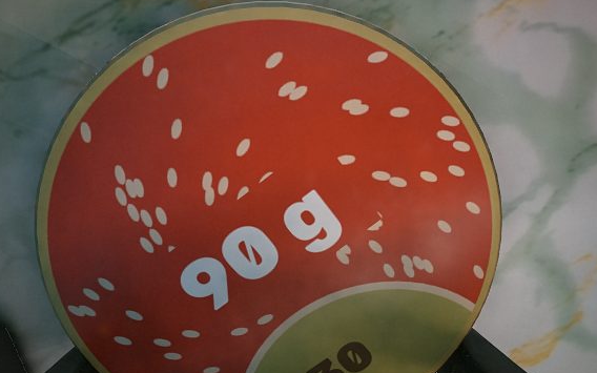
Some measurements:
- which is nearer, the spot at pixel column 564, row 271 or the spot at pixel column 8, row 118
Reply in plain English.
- the spot at pixel column 8, row 118
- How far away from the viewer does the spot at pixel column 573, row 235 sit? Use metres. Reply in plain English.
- Roughly 0.113 metres.
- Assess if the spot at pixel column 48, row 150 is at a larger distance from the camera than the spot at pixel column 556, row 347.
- Nope
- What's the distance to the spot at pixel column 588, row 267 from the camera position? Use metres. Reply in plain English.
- 0.116 metres or so.
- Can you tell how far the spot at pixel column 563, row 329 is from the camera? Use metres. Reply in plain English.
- I'd say 0.121 metres.
